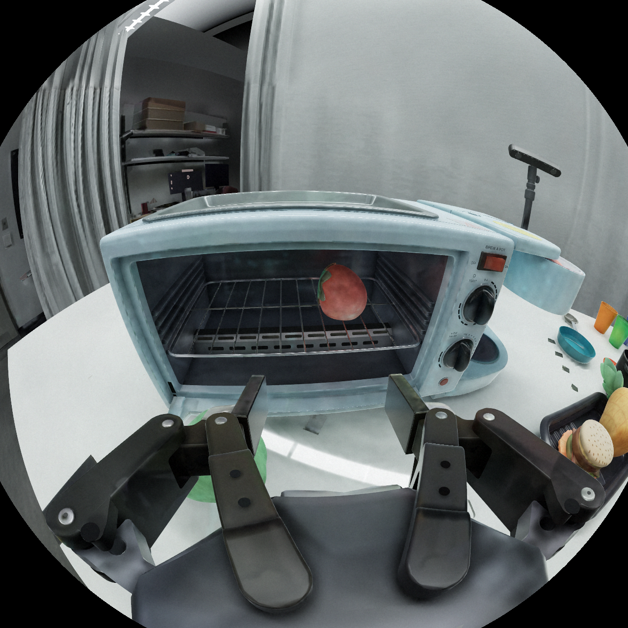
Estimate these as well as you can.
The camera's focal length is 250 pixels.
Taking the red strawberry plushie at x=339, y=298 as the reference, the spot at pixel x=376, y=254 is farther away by ten centimetres.
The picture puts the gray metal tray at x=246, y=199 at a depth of twenty-six centimetres.
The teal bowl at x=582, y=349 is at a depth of thirty-two centimetres.
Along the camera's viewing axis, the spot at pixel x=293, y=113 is eighty-two centimetres out.
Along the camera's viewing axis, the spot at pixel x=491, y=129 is fifty-six centimetres out.
